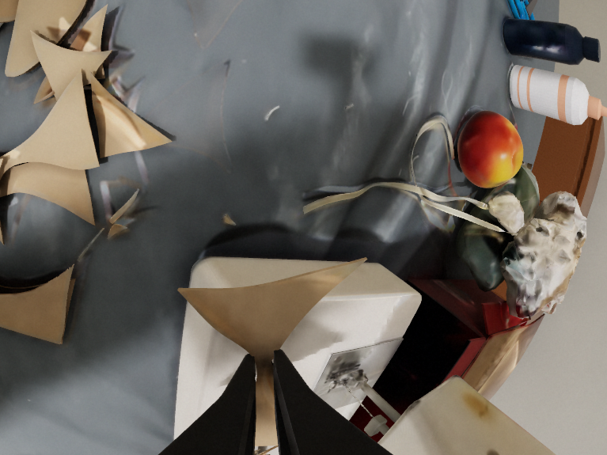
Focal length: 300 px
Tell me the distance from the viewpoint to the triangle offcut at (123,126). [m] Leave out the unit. 0.134
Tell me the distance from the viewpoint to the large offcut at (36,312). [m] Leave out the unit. 0.128
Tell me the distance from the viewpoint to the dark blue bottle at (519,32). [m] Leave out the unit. 0.233
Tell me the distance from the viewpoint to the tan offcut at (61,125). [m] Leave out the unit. 0.107
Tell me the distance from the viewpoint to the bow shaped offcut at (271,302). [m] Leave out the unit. 0.091
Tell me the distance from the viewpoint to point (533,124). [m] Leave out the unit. 0.363
